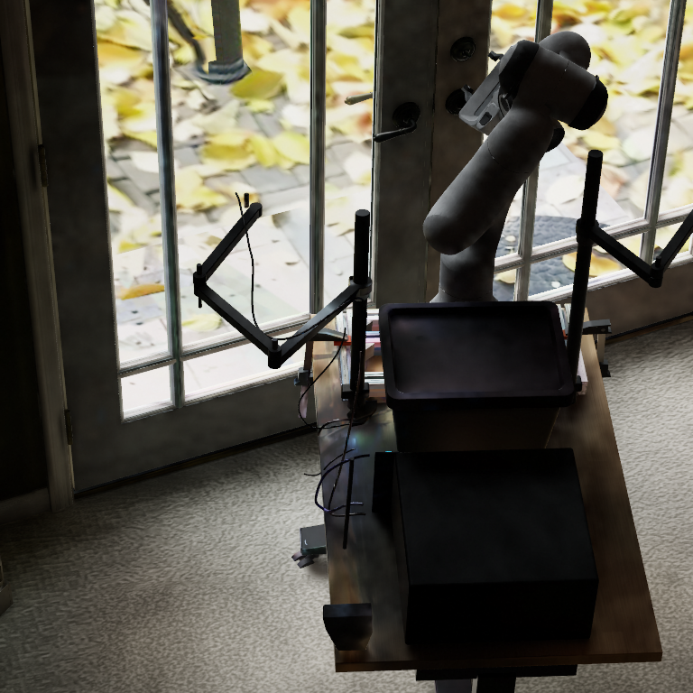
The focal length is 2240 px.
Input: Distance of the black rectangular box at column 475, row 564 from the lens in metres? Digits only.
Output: 4.03
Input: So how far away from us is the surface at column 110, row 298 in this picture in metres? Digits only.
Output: 5.00
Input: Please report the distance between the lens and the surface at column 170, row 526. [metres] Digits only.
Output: 5.29
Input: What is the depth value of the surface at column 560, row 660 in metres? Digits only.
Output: 4.09
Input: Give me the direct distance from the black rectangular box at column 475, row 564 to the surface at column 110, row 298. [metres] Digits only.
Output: 1.34
